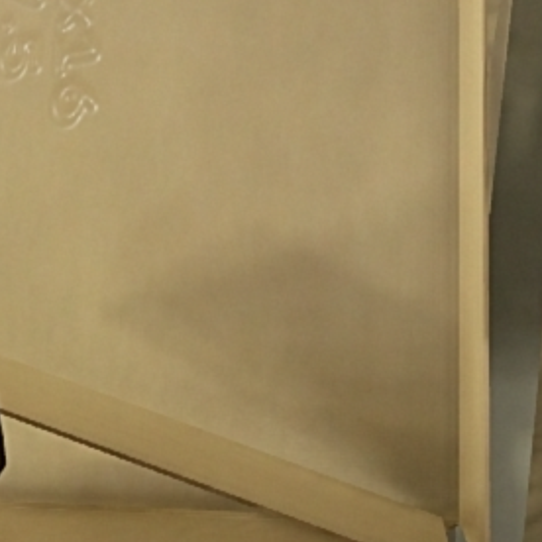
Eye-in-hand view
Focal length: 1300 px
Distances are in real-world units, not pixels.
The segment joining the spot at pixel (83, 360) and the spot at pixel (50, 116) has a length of 4 cm.
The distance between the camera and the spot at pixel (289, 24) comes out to 20 cm.
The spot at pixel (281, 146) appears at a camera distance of 20 cm.
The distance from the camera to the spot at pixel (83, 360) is 21 cm.
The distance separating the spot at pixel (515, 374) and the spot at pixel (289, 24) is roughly 15 cm.
